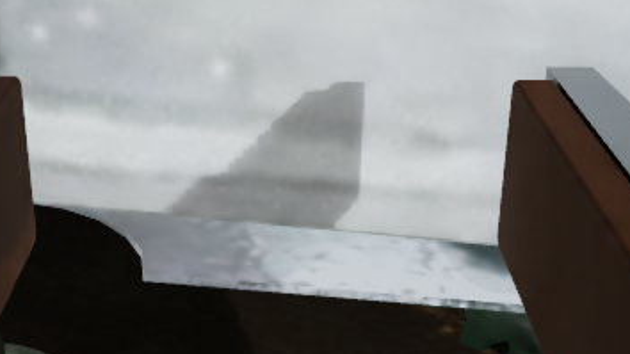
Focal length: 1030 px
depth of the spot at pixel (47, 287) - 0.259 m
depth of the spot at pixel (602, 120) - 0.073 m
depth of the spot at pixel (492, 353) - 0.255 m
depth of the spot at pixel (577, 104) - 0.076 m
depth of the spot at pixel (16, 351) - 0.225 m
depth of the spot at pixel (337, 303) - 0.268 m
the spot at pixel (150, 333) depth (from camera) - 0.246 m
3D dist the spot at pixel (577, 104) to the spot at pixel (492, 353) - 0.187 m
